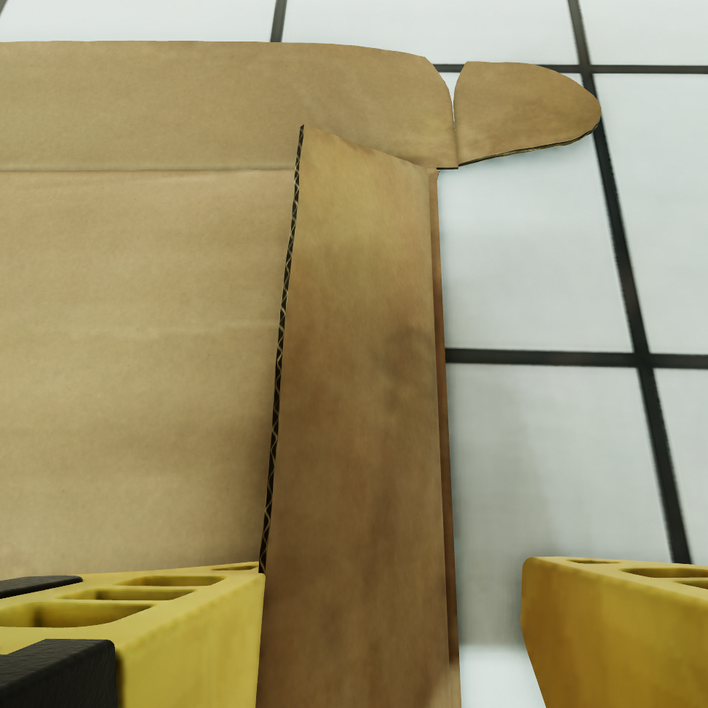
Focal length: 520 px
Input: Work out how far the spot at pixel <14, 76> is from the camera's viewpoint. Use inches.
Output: approximately 6.4 in
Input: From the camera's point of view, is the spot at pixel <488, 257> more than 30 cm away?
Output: no
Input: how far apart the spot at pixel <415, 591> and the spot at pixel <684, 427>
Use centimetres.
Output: approximately 7.3 cm
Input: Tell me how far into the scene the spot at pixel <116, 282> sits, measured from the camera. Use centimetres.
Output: approximately 13.5 cm
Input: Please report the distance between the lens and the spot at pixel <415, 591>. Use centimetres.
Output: approximately 9.4 cm
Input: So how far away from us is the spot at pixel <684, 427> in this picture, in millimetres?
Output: approximately 117 mm
